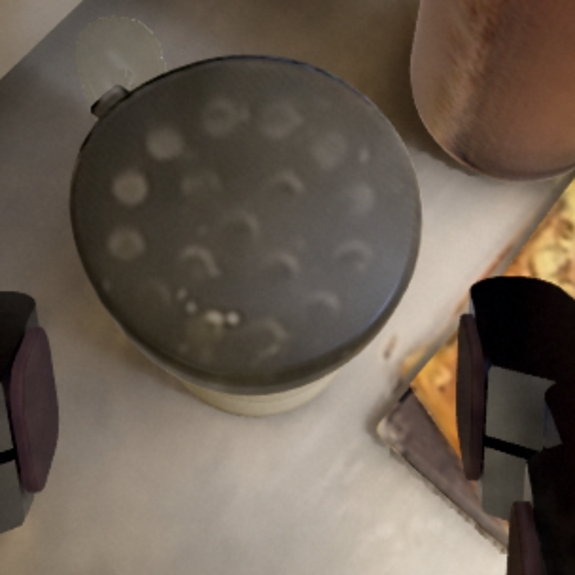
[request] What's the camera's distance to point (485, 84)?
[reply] 9.8 in
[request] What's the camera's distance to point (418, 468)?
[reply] 10.8 in
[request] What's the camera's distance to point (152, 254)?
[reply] 7.6 in
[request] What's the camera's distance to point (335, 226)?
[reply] 7.6 in
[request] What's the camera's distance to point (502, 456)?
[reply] 6.8 in
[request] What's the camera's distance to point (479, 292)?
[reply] 7.8 in
